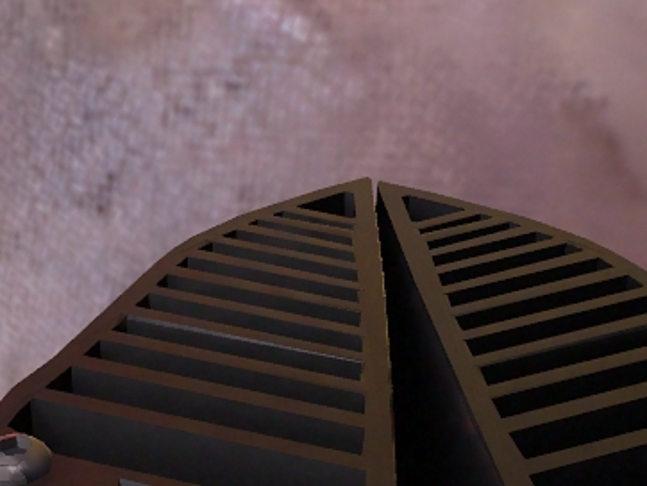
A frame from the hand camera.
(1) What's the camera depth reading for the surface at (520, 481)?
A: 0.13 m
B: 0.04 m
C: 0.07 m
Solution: C
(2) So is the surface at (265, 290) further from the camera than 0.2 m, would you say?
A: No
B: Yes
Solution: A
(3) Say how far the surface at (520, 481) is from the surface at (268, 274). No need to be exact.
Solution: 0.03 m
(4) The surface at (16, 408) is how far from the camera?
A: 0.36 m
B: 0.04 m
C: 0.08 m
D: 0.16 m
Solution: C
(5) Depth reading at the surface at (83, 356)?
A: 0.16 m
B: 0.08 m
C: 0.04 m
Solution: B
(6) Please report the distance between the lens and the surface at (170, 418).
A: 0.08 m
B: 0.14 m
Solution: A
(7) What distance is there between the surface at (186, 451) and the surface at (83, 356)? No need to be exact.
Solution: 0.01 m
